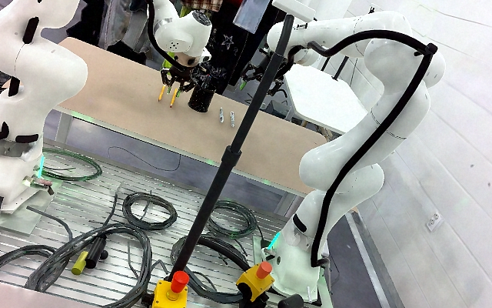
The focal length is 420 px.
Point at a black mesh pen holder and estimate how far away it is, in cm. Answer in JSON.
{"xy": [210, 93], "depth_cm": 159.5}
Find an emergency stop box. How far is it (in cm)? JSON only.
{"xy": [174, 297], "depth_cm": 93.7}
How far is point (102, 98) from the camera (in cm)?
139.1
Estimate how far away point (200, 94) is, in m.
1.59
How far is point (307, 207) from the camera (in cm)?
116.1
